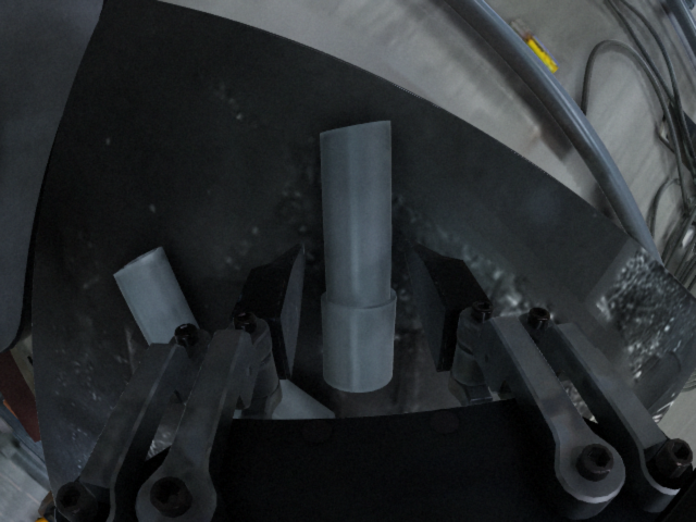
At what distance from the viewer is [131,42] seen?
123 millimetres

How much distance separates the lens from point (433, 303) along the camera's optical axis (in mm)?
95

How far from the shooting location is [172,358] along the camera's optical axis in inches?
2.27

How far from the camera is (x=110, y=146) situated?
0.446 feet

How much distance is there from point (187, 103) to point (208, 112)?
0.01 m

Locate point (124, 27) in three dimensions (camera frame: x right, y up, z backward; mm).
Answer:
(-103, 107, -120)

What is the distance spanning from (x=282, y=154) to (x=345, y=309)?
66 millimetres

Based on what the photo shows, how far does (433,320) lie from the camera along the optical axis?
9.6 centimetres

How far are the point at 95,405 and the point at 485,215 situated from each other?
9.74 inches

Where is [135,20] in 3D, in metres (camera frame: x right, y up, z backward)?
(-0.097, 0.110, -0.119)

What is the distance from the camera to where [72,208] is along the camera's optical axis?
14.3 cm

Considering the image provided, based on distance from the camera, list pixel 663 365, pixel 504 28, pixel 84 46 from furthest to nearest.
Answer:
1. pixel 504 28
2. pixel 84 46
3. pixel 663 365

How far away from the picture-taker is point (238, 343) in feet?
0.20

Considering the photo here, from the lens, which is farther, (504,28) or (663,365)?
(504,28)

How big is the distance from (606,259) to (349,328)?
139mm

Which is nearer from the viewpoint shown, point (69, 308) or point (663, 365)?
point (69, 308)

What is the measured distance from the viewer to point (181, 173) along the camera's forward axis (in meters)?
0.14
